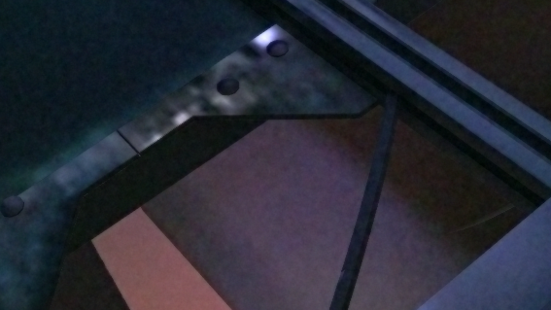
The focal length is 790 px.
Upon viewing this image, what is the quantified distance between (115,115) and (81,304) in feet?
0.706

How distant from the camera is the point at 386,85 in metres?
0.268

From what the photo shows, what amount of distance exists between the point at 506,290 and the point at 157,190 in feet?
0.464

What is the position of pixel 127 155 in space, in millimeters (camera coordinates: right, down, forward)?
(-52, 0, 275)

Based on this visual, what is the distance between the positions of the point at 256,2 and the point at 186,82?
0.043m

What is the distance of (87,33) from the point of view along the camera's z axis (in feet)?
1.055

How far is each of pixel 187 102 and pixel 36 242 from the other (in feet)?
0.241

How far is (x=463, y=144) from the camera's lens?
25.9cm

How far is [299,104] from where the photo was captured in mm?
281

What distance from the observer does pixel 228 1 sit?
1.061ft

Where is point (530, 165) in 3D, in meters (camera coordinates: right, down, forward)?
(0.074, 0.003, 0.234)

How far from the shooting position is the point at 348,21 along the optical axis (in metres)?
0.288

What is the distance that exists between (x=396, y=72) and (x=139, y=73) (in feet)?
0.330

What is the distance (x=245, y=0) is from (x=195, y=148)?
65 mm

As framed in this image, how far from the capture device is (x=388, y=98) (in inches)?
10.52

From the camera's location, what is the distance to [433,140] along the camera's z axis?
0.866 ft

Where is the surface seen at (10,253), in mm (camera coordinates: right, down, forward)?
(-87, 32, 256)

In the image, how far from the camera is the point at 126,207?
29.1cm
